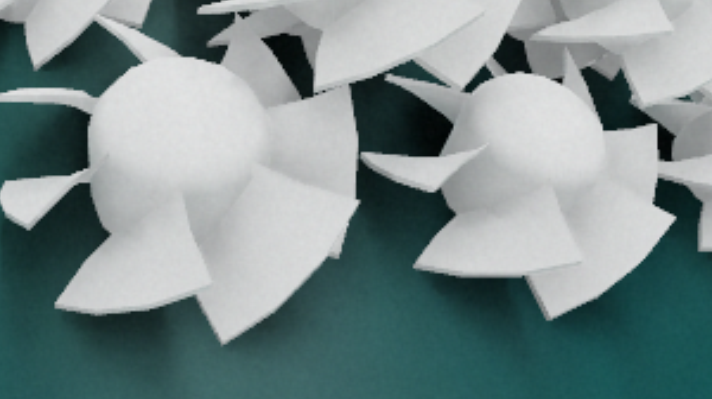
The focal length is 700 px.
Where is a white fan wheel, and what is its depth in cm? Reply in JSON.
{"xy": [240, 169], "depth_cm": 7.6}
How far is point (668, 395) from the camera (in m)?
0.082
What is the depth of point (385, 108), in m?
0.110
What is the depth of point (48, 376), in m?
0.069
